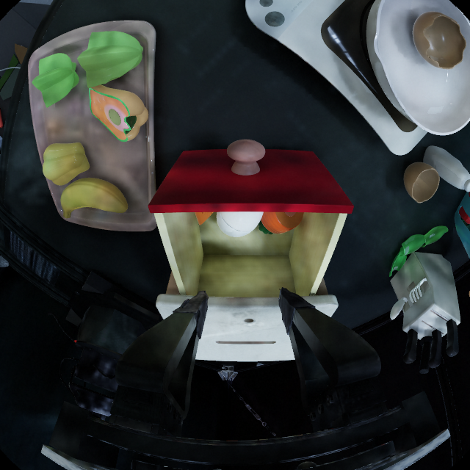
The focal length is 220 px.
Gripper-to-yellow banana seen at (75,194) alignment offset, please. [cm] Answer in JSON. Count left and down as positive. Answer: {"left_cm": 16.9, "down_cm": -4.6}
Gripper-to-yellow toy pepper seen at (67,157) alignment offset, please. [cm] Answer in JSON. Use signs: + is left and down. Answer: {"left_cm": 17.4, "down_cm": -8.5}
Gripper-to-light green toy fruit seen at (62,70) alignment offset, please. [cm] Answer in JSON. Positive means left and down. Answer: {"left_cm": 14.1, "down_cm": -16.2}
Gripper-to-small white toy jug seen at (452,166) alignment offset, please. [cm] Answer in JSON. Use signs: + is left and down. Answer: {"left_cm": -20.5, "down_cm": -9.3}
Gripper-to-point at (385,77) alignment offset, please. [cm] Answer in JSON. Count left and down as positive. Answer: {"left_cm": -8.4, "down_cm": -13.9}
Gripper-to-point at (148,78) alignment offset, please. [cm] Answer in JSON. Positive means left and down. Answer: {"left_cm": 7.3, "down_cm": -14.0}
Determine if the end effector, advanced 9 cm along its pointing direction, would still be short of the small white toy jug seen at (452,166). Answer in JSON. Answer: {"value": false}
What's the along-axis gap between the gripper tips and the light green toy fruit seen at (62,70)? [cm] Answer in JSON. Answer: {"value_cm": 4.9}
